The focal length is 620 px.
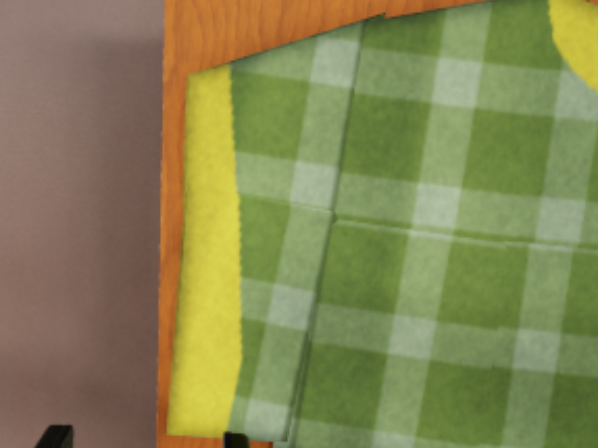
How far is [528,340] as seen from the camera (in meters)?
0.216

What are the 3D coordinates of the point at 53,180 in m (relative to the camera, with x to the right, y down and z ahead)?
(-0.124, -0.022, 0.295)

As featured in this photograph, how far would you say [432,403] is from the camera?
21.5 cm

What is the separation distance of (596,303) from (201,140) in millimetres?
139

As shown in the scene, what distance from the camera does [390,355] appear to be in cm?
21.2

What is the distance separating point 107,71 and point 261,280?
0.153 m

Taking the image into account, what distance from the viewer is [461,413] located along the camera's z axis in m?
0.217

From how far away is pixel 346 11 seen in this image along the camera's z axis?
0.204 m

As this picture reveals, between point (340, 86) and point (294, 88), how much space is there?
0.048 ft

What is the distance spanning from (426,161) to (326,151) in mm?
32

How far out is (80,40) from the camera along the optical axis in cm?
29.0

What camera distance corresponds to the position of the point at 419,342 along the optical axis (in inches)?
8.37

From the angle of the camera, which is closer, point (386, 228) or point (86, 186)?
point (386, 228)

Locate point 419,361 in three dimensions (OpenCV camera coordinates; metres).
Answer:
(0.038, 0.045, 0.213)

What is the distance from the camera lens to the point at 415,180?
20.7 centimetres

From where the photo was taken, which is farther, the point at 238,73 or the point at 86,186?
the point at 86,186
